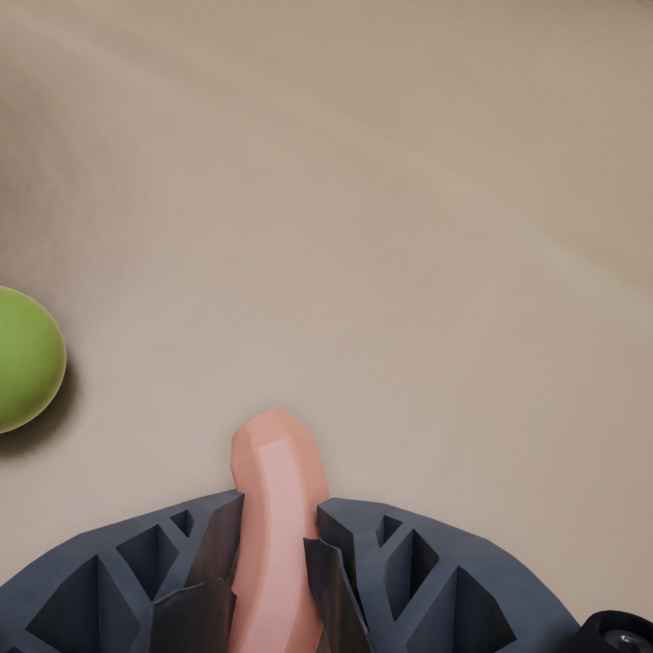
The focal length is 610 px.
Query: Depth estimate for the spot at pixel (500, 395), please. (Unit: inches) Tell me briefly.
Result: 7.0 in.
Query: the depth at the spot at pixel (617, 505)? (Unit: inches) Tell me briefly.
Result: Estimated at 6.7 in.
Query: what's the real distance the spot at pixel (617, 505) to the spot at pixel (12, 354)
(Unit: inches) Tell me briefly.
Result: ~6.2 in
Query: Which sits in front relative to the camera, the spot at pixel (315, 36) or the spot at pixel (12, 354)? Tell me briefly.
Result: The closer one is the spot at pixel (12, 354).
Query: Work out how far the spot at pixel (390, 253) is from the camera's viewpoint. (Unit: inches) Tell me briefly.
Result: 7.6 in.
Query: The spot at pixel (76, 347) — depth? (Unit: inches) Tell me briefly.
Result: Its depth is about 6.3 in.
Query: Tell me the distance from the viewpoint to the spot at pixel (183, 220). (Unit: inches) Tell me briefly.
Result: The camera is 7.3 in from the spot at pixel (183, 220).
